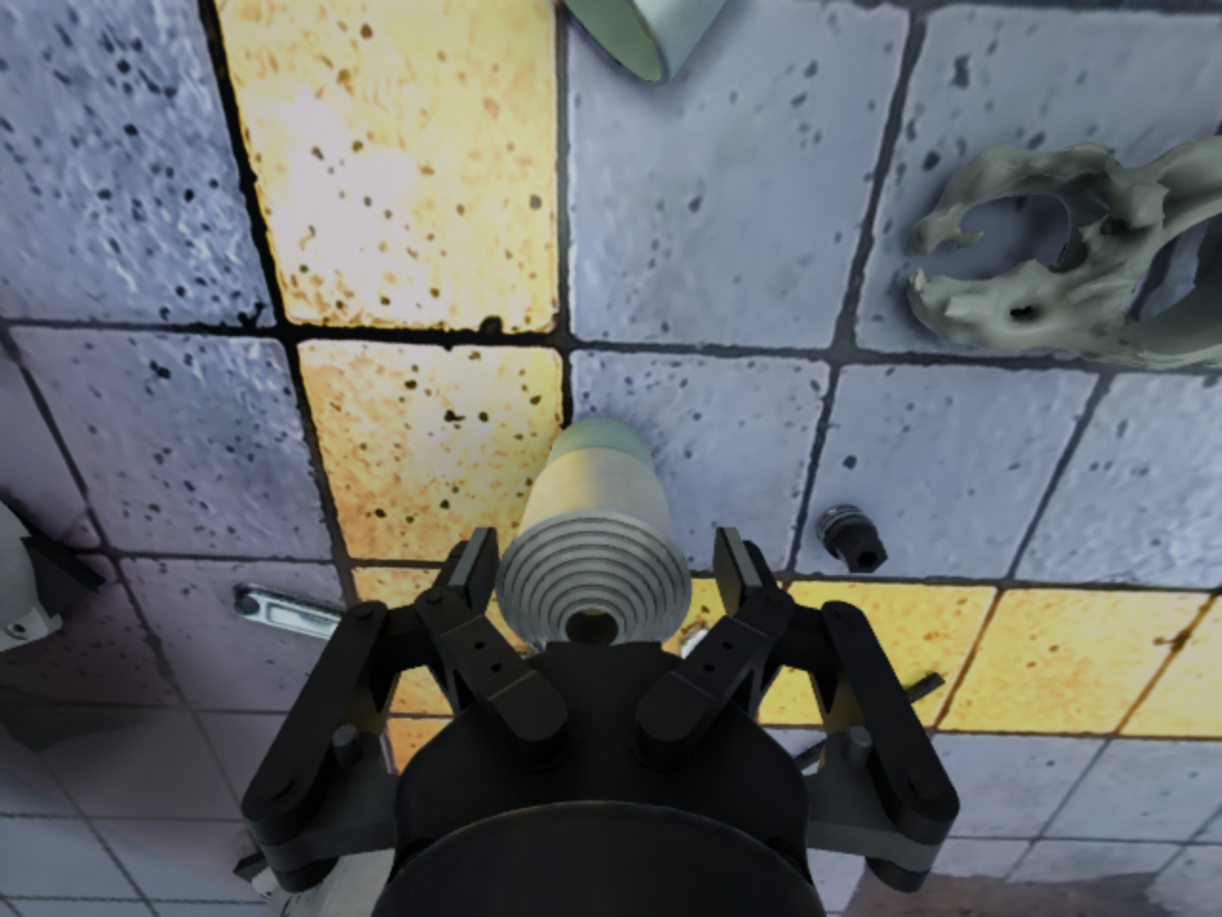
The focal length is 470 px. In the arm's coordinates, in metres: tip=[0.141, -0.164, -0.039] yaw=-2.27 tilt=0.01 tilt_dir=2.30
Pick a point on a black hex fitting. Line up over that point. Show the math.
Black hex fitting: pixel (846, 530)
Spot straight below the gripper: (607, 485)
Offset right in the picture ≈ 0.145 m
Offset up in the picture ≈ -0.050 m
Picture right, in the arm's axes = (cos(yaw), sin(yaw)) = (cos(-2.27), sin(-2.27)) = (-0.644, -0.765)
Picture up, in the arm's axes = (-sin(yaw), cos(yaw)) = (0.765, -0.644)
Move = offset right · picture right + offset up · picture up = 0.145 · (-0.644, -0.765) + (-0.050) · (0.765, -0.644) = (-0.132, -0.079) m
Target = tip + move = (0.141, -0.164) + (-0.132, -0.079) = (0.009, -0.243) m
Distance to move = √((-0.132)² + (-0.079)²) = 0.154 m
Lined up already (within 0.02 m)? 0.154 ≥ 0.02, so no
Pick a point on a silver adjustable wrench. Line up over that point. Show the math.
Silver adjustable wrench: pixel (291, 610)
Spot straight below the gripper: (607, 485)
Offset right in the picture ≈ -0.222 m
Offset up in the picture ≈ -0.127 m
Picture right, in the arm's axes = (cos(yaw), sin(yaw)) = (cos(-2.27), sin(-2.27)) = (-0.644, -0.765)
Picture up, in the arm's axes = (-sin(yaw), cos(yaw)) = (0.765, -0.644)
Move = offset right · picture right + offset up · picture up = -0.222 · (-0.644, -0.765) + (-0.127) · (0.765, -0.644) = (0.046, 0.252) m
Target = tip + move = (0.141, -0.164) + (0.046, 0.252) = (0.187, 0.088) m
Distance to move = √(0.046² + 0.252²) = 0.256 m
Lined up already (within 0.02 m)? 0.256 ≥ 0.02, so no
